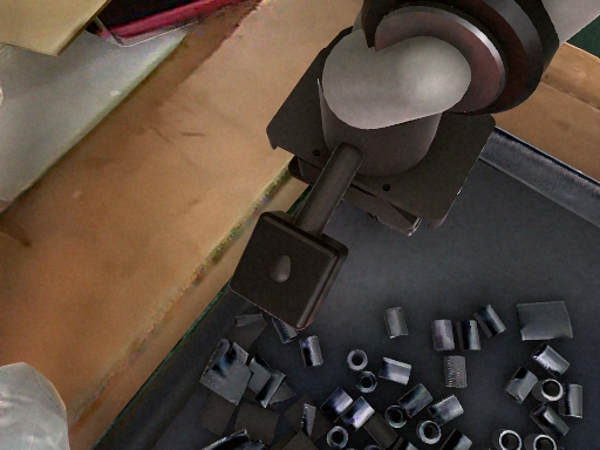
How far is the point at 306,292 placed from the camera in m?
0.218

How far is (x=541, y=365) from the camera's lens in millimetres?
314

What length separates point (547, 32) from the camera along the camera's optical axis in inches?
5.17

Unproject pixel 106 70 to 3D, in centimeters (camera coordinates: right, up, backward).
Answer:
(-17.3, 13.7, -44.2)

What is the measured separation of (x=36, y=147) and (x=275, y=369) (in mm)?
280

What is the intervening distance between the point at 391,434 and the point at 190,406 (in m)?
0.135

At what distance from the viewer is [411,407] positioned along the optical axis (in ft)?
1.012

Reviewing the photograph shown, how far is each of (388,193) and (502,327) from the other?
0.468 ft

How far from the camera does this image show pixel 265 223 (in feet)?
0.731

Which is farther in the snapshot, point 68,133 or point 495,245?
point 68,133

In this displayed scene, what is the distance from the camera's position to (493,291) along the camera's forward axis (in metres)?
0.340

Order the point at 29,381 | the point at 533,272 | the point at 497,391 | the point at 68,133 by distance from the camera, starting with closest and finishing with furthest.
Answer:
the point at 29,381 → the point at 497,391 → the point at 533,272 → the point at 68,133

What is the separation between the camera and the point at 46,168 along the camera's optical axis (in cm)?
41.4

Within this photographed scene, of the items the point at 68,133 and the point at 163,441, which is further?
the point at 68,133

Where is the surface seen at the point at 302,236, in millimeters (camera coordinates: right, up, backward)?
(1, -5, -218)

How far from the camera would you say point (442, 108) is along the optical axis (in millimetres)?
145

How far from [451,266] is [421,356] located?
0.067 meters
